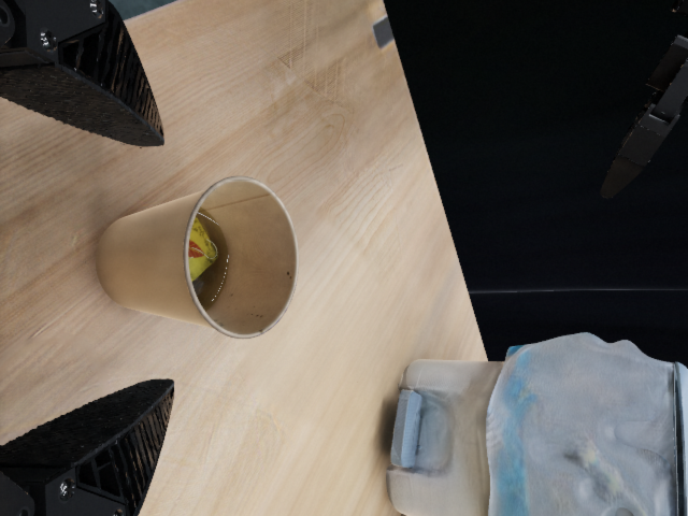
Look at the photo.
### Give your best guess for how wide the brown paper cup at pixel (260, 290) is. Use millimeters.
~66 millimeters.

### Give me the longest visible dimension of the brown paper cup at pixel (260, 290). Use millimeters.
~96 millimeters.

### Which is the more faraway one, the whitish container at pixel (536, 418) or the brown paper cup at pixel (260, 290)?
The whitish container.

